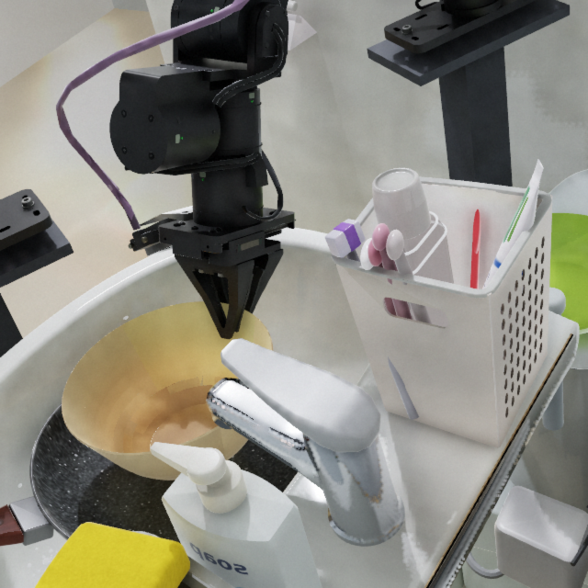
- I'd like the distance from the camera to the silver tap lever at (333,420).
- 56.4 cm
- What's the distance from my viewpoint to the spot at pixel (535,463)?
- 110.3 cm
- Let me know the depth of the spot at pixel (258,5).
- 70.3 cm
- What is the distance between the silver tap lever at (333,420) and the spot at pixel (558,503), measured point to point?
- 52.6 cm
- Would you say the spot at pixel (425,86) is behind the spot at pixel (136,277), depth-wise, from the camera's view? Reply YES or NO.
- YES
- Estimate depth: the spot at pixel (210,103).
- 70.9 cm
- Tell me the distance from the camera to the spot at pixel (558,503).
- 100.3 cm
